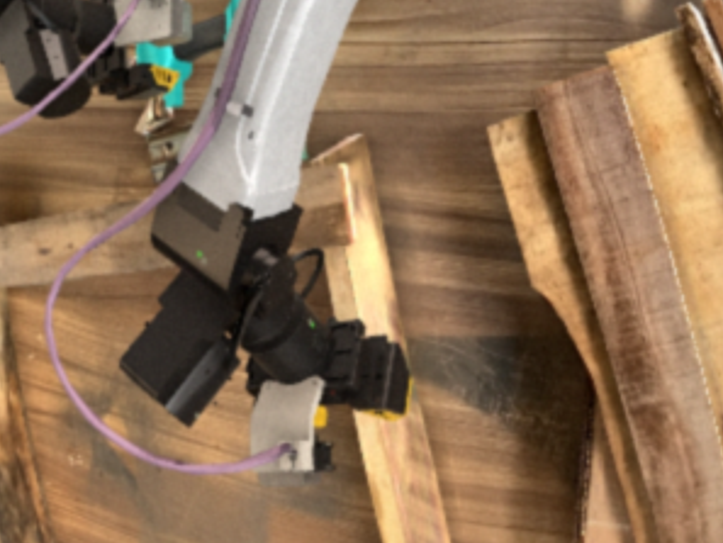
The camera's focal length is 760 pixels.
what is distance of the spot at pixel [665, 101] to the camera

Approx. 22.3in

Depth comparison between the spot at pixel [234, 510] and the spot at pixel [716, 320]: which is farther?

The spot at pixel [234, 510]

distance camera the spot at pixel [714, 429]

Approx. 21.8in

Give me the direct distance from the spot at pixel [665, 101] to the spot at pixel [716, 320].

Approx. 7.2in

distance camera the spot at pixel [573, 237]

Approx. 24.0in

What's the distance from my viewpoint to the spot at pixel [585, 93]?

Approx. 22.7in

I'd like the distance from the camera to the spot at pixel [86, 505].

Approx. 41.4in

